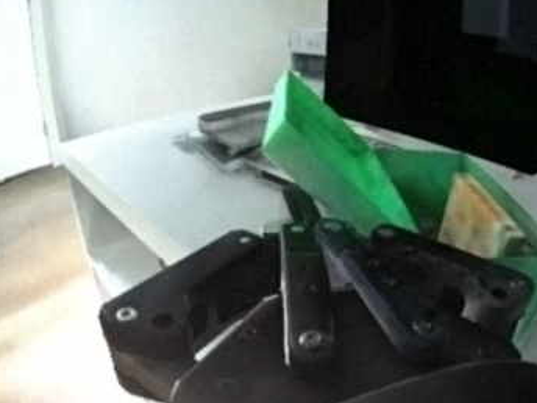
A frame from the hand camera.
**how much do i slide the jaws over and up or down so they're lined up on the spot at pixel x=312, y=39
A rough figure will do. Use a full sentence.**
The sideways and vertical offset from the gripper's axis to the spot at pixel x=312, y=39 is 4 inches right and 3 inches up.

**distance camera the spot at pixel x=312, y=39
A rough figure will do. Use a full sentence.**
The z-distance from the camera to the spot at pixel x=312, y=39 is 21 inches.

